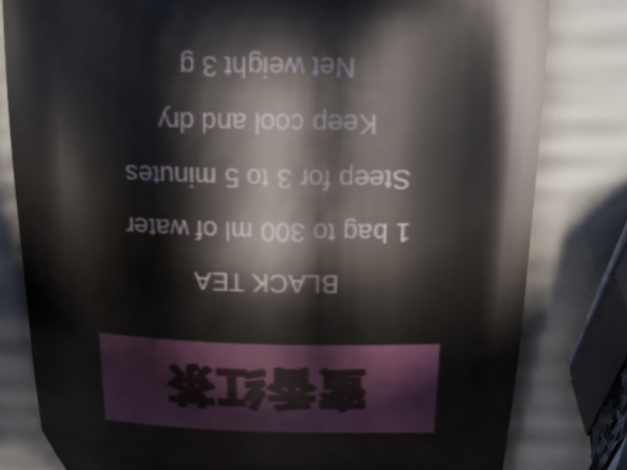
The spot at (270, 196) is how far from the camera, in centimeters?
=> 13.0 cm
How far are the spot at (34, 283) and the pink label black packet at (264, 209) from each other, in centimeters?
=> 4.0 cm
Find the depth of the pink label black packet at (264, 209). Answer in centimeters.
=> 13.0 cm
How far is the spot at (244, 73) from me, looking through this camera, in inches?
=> 5.0 in
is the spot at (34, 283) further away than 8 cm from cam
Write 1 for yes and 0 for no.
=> 1
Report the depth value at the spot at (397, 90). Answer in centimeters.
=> 12.7 cm
